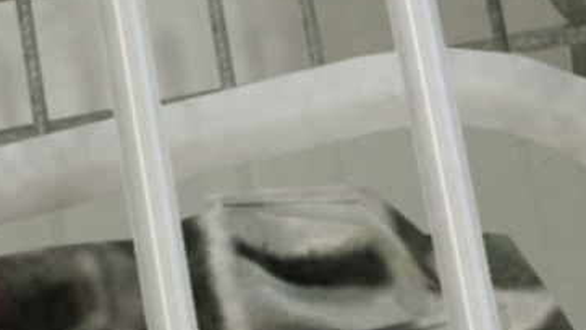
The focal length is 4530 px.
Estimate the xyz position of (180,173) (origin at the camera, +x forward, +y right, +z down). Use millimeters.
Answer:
(830, -21, 2)

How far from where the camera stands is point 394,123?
0.829 metres

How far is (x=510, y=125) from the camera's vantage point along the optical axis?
825 millimetres

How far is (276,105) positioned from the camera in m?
0.823

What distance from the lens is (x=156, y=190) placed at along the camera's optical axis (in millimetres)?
310

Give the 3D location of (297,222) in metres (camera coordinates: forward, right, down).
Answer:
(0.829, 0.001, 0.011)

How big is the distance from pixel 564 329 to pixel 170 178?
514mm

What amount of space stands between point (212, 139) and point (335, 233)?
0.096 feet

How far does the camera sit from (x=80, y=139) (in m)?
0.825

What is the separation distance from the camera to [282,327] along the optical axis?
2.658 ft

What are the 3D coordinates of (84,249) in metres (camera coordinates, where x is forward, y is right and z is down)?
(0.825, -0.038, 0.015)

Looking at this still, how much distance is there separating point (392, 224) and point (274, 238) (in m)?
0.022

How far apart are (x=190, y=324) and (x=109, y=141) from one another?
0.519 m

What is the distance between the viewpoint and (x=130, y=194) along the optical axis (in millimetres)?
311

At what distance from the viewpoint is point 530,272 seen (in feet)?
2.705

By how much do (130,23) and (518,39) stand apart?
0.667m

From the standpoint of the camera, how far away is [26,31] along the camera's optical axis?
992 mm
